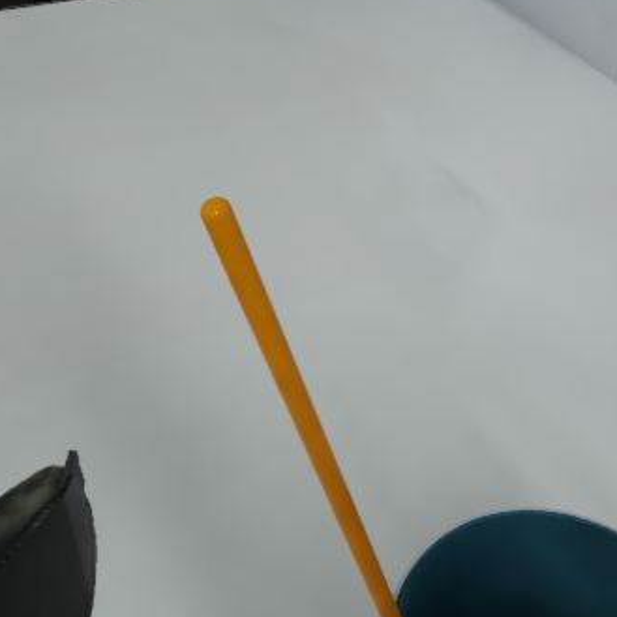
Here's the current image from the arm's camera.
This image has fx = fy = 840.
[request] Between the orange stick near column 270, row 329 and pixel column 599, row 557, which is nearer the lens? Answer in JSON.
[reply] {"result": "orange stick near column 270, row 329"}
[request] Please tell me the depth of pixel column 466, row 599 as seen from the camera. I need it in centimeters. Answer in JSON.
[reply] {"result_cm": 22.8}
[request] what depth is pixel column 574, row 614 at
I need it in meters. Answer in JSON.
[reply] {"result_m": 0.227}
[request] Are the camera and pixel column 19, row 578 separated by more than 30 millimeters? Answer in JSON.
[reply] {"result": true}
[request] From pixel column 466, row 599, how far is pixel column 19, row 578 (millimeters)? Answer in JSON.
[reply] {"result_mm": 178}
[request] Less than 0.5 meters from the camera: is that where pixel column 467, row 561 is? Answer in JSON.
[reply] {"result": true}
